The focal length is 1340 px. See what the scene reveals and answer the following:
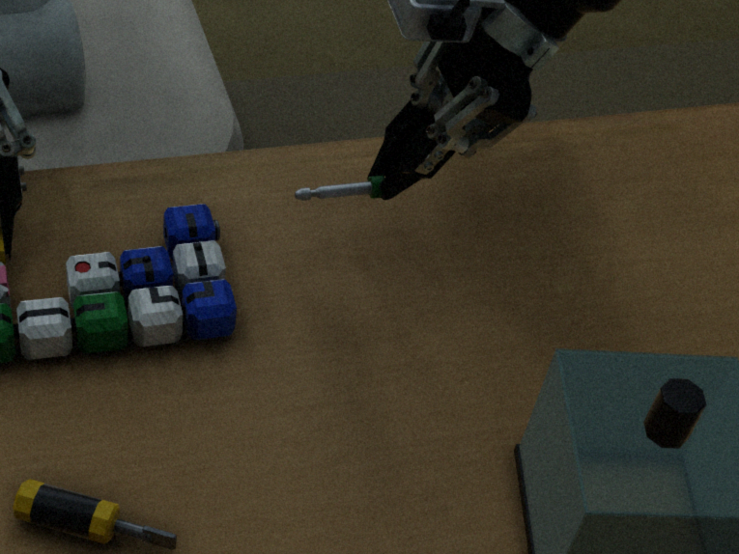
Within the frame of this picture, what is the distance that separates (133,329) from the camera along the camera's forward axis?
0.781m

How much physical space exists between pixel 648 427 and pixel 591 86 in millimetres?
1593

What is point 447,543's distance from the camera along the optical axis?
73.3 centimetres

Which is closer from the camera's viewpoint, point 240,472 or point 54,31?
point 240,472

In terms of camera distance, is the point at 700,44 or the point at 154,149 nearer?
the point at 154,149

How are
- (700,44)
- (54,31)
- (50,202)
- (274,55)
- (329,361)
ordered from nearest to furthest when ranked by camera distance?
1. (329,361)
2. (50,202)
3. (54,31)
4. (274,55)
5. (700,44)

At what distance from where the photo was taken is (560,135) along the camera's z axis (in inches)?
38.32

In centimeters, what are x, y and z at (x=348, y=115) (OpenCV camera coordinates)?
(-3.3, -25.0, 207.5)

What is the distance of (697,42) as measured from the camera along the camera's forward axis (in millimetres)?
2323

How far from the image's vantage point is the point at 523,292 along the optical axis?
865 millimetres

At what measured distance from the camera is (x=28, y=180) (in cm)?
87.3

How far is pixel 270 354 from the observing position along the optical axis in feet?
2.637

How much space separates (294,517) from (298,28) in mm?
1572

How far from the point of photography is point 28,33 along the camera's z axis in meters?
1.528

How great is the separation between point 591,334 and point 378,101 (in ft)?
4.270

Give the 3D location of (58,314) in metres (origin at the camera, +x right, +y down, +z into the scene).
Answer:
(-0.177, 0.021, 0.765)

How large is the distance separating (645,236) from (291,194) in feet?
0.797

